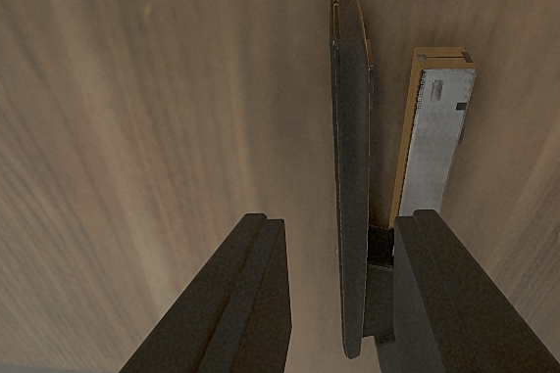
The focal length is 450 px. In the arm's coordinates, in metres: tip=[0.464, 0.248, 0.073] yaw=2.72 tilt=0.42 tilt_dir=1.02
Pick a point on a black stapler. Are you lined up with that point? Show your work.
Black stapler: at (431, 124)
Where the gripper would land: (350, 113)
Error right in the picture: about 0.024 m
Error up in the picture: about -0.011 m
Picture right, in the arm's axes = (cos(yaw), sin(yaw)) = (cos(2.72), sin(2.72)) = (-0.912, 0.409)
Picture up, in the arm's axes = (-sin(yaw), cos(yaw)) = (-0.409, -0.912)
Move = error right * picture right + error up * picture up = 0.024 * (-0.912, 0.409) + (-0.011) * (-0.409, -0.912) = (-0.017, 0.020) m
Goal = tip + move = (0.464, 0.248) + (-0.017, 0.020) = (0.447, 0.268) m
Length of the move = sqrt((-0.017)^2 + 0.020^2) = 0.026 m
Lined up (within 0.02 m)? 0.026 >= 0.02, so no
